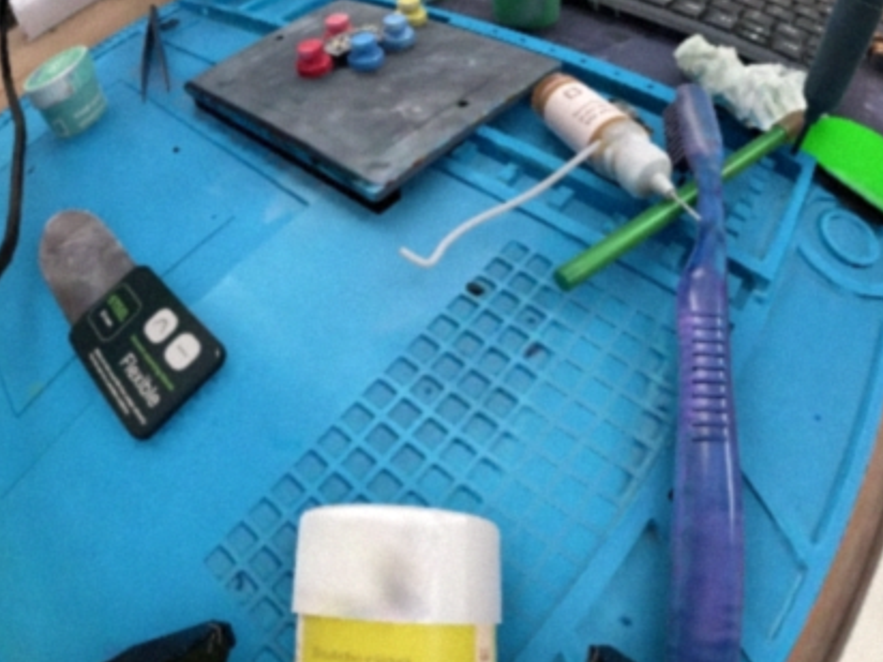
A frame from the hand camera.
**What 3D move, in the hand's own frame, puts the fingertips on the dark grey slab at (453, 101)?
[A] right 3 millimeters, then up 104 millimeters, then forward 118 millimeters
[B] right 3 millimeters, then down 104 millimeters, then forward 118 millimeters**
[A]

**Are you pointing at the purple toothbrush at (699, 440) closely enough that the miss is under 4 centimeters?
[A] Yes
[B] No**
[B]

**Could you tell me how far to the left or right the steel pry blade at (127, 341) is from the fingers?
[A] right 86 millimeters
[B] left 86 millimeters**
[B]

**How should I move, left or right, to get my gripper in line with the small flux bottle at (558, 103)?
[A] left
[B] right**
[B]

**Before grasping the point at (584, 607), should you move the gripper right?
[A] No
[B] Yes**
[B]

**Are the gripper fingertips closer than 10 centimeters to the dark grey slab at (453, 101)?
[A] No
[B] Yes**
[A]

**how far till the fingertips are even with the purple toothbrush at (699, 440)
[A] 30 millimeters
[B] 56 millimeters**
[A]

